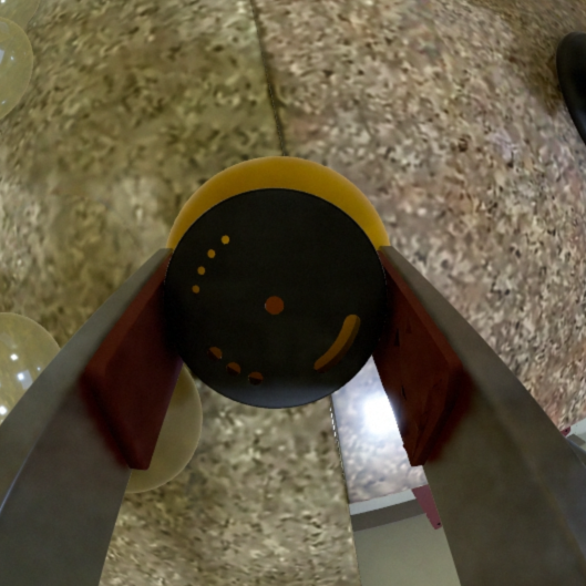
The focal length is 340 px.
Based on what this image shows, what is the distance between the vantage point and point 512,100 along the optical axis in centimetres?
17.2

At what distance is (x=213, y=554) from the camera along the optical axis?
7.96 inches

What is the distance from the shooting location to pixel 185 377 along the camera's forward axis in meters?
0.151

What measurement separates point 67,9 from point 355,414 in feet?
1.181

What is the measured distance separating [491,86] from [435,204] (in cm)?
10.0

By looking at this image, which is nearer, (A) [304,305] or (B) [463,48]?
(A) [304,305]

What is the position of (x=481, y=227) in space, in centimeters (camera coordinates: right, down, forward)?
(11.3, -4.0, 18.1)

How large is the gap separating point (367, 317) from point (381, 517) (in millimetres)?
1402

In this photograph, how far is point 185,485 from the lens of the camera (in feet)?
0.637

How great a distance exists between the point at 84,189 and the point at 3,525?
0.664ft

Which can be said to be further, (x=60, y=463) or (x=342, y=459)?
(x=342, y=459)

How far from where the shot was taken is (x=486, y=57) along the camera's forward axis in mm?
168

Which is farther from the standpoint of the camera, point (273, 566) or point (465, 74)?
point (273, 566)

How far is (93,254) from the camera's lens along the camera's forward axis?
177mm

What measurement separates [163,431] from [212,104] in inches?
6.68

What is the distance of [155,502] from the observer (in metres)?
0.196

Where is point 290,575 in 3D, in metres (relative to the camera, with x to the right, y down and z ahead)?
(-0.002, 0.225, 0.206)

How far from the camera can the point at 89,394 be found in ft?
0.120

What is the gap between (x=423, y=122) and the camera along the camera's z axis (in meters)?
0.173

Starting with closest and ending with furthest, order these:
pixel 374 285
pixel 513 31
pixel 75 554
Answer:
pixel 75 554 < pixel 374 285 < pixel 513 31

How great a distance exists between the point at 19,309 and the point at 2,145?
120 millimetres

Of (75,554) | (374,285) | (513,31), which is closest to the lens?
(75,554)

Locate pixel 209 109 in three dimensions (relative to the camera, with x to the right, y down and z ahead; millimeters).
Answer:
(-47, -104, 170)
